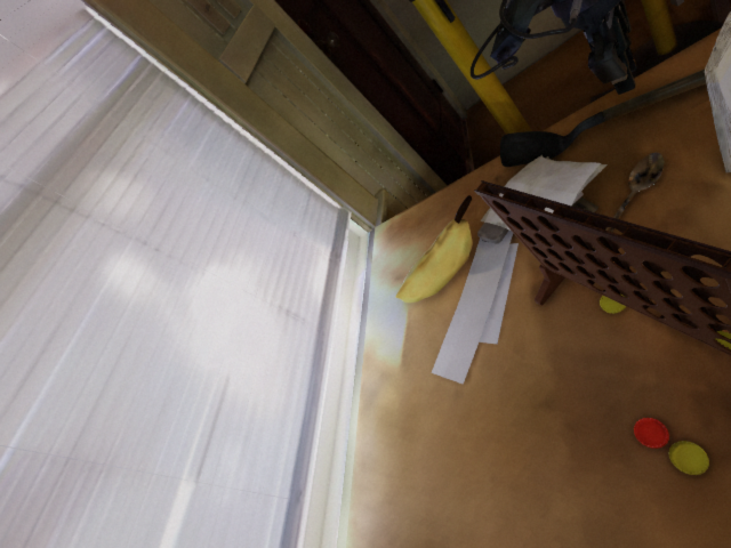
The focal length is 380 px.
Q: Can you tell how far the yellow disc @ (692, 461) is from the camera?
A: 39.3 centimeters
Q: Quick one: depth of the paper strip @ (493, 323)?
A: 64.1 centimeters
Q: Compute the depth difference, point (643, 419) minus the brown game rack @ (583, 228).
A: 9.2 centimeters
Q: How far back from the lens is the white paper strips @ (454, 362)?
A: 65.6 centimeters
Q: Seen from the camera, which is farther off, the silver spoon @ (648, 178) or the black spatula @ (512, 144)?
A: the black spatula
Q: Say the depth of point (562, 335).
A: 55.3 centimeters
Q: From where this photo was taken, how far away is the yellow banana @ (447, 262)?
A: 72.8 centimeters
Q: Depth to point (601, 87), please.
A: 171.6 centimeters
